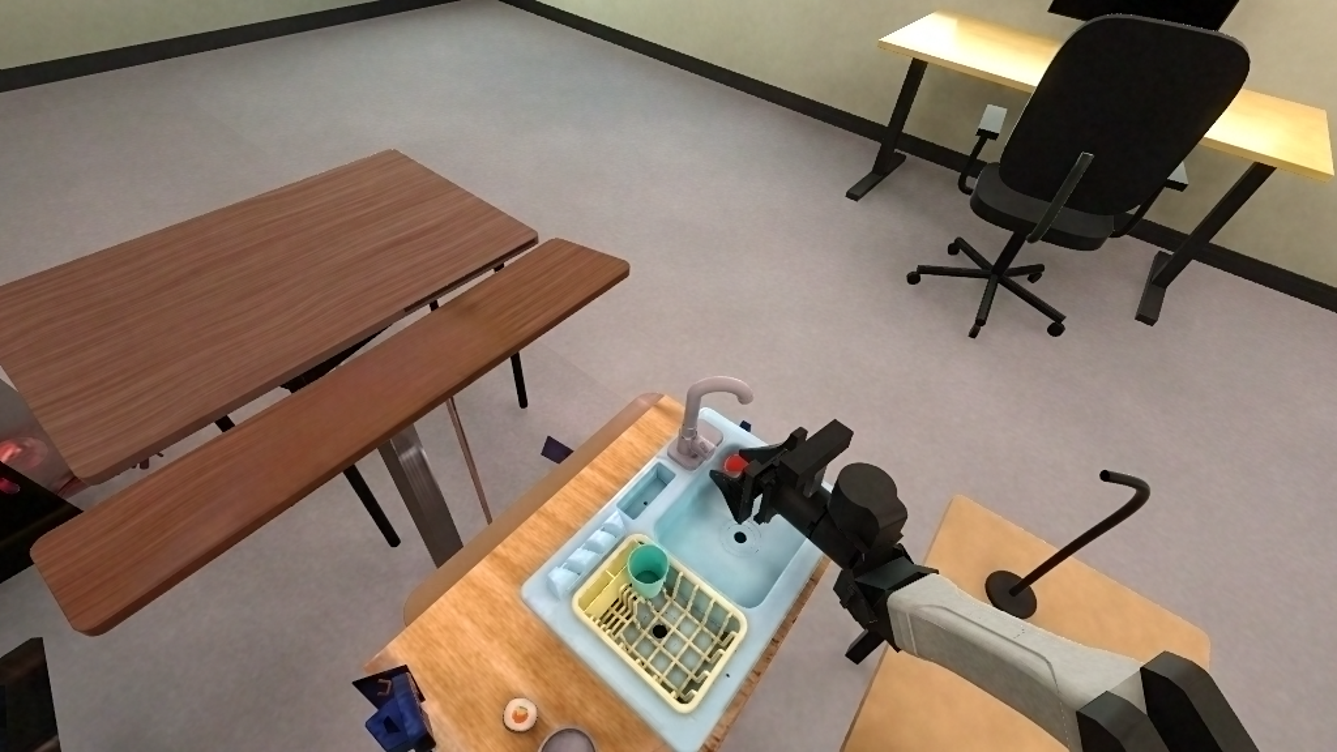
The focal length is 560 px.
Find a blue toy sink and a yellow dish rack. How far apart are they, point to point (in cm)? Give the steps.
Blue toy sink: at (653, 503), depth ≈ 77.2 cm
Yellow dish rack: at (602, 598), depth ≈ 68.4 cm
Gap across the image ≈ 11.3 cm
Depth gap = 77.2 − 68.4 = 8.8 cm
Total distance = √(gap across the image² + depth gap²) = √(11.3² + 8.8²) = 14.3 cm
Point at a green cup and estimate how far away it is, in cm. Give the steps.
Location: (641, 558)
Opposite edges: (637, 592), (655, 545)
Size in the image = √((655 − 637)² + (592 − 545)²) = 50 px
Actual size ≈ 6.1 cm
Distance = focal length × actual size ÷ size in the image = 560 × 6.1 ÷ 50 = 68.3 cm
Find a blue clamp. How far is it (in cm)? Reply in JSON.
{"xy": [409, 725], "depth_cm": 58.5}
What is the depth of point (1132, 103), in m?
1.611
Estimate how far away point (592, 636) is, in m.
0.649
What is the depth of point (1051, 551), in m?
0.895
